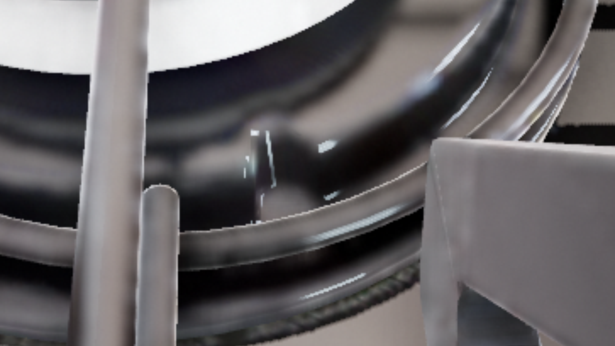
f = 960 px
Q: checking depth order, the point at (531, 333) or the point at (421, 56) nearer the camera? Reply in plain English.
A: From the camera's viewpoint, the closer of the point at (531, 333) and the point at (421, 56) is the point at (531, 333).
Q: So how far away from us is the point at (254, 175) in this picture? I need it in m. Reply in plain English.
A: The distance from the camera to the point at (254, 175) is 0.121 m.
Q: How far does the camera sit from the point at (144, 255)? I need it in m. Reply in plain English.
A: The point at (144, 255) appears at a camera distance of 0.107 m.
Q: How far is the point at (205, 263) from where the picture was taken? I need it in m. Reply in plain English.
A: The estimated depth of the point at (205, 263) from the camera is 0.113 m.
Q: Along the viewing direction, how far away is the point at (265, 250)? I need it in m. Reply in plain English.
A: Judging by eye, the point at (265, 250) is 0.114 m from the camera.
